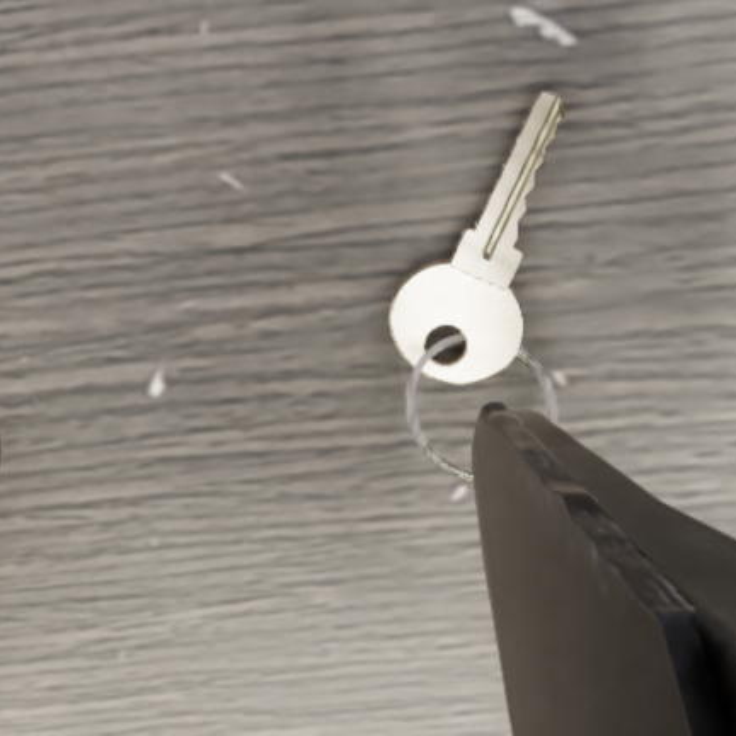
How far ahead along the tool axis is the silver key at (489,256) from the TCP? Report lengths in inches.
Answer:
roughly 1.5 in
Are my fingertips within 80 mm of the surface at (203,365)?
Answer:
yes
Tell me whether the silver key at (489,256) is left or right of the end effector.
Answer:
right
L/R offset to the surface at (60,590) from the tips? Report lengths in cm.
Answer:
left by 3.0 cm
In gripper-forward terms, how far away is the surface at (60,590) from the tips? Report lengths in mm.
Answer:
roughly 8 mm
